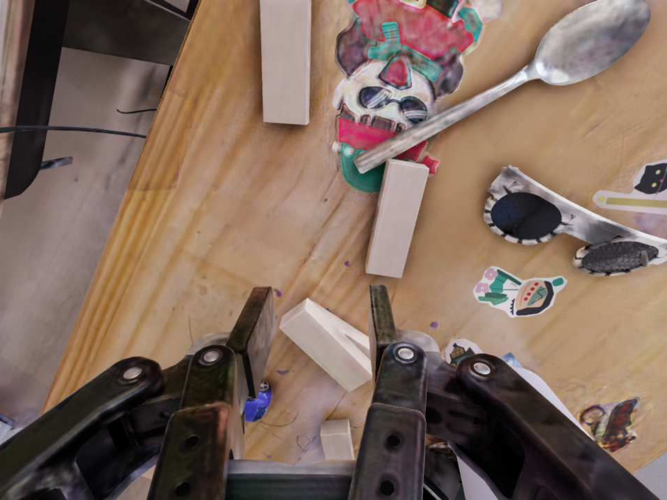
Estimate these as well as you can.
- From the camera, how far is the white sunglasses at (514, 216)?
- 21.9 centimeters
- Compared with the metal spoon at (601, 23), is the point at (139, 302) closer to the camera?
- no
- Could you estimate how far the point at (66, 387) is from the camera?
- 30.9 centimeters
